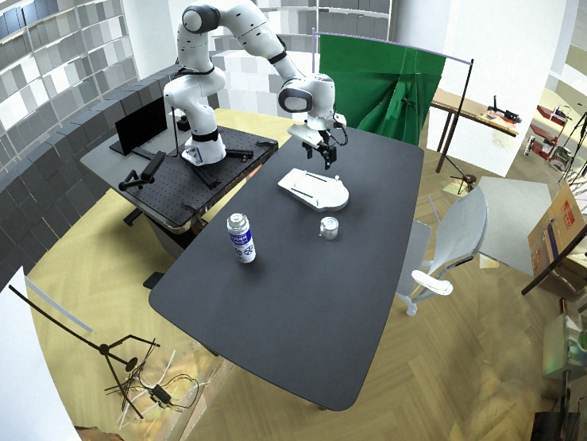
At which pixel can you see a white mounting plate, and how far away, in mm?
(308,183), 1049 mm

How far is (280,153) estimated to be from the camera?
1.239 metres

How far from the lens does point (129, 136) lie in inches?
49.30

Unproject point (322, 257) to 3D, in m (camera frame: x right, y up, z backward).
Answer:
(0.094, -0.117, -0.839)

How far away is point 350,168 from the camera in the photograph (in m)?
1.150

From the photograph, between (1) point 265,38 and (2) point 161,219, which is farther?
(2) point 161,219

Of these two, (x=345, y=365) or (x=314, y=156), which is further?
(x=314, y=156)

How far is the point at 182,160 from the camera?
1.205m

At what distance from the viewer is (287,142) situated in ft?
4.291

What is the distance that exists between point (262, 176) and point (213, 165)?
0.795 ft

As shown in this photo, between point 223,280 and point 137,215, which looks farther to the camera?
point 137,215

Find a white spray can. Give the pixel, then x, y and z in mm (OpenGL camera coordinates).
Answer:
(237, 224), at (-150, -11, -706)

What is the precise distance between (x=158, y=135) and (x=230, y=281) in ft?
3.817

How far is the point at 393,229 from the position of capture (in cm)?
90.9

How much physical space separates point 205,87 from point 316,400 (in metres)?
1.061

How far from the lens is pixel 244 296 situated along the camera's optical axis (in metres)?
0.748

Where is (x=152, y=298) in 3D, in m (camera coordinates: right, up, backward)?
(-0.447, -0.247, -0.735)

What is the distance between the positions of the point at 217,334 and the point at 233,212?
46.7 centimetres

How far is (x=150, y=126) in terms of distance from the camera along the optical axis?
1.355 metres
